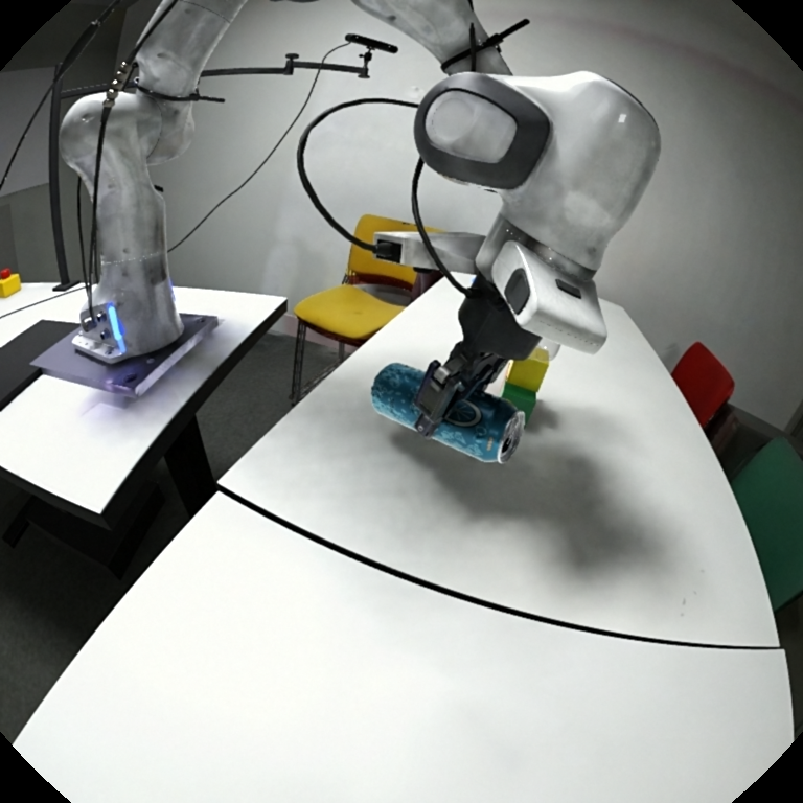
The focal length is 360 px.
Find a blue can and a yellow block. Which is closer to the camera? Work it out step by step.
Blue can: pixel (468, 431), depth ≈ 32.5 cm
Yellow block: pixel (529, 377), depth ≈ 48.5 cm
Compare the depths: 32.5 < 48.5
Closer to the camera: blue can
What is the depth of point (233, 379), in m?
1.728
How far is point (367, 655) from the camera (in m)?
0.228
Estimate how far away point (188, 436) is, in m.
0.590
